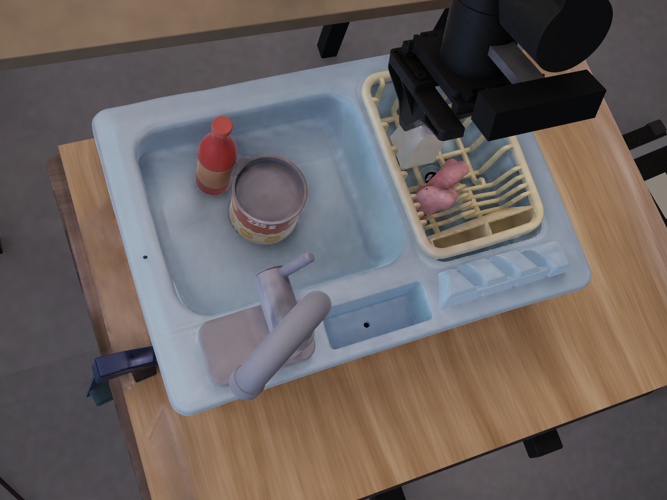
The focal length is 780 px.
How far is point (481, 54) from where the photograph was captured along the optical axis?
0.58 metres

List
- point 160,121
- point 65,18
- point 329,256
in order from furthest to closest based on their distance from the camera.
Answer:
1. point 65,18
2. point 329,256
3. point 160,121

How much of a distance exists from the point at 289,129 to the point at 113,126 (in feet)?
0.57

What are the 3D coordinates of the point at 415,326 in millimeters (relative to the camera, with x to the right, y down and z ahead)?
(70, 65, 664)

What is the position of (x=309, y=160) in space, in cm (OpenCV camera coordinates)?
(-2.3, -8.6, 75.5)

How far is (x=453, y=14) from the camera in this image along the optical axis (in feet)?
1.91

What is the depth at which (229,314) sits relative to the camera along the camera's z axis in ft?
2.04

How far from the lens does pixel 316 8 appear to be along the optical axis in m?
0.88

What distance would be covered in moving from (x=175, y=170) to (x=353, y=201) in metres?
0.17

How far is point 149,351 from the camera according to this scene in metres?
0.66

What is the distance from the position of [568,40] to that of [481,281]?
235 mm

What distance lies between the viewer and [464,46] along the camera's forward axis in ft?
1.92

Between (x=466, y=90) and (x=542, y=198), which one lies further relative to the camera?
(x=542, y=198)

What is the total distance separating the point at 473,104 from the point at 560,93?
6.9cm

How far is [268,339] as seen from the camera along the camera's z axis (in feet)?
1.55

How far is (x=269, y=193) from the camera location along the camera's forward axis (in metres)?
0.68

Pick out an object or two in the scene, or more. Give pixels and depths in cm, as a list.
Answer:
- blue clamp [102, 365]: 63.7 cm
- yellow dish rack [499, 224]: 75.3 cm
- red bottle [218, 179]: 68.7 cm
- gray faucet knob [299, 261]: 58.5 cm
- gray faucet spout [256, 363]: 46.9 cm
- pink toy animal [438, 187]: 72.8 cm

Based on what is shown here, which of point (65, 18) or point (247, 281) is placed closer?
point (247, 281)
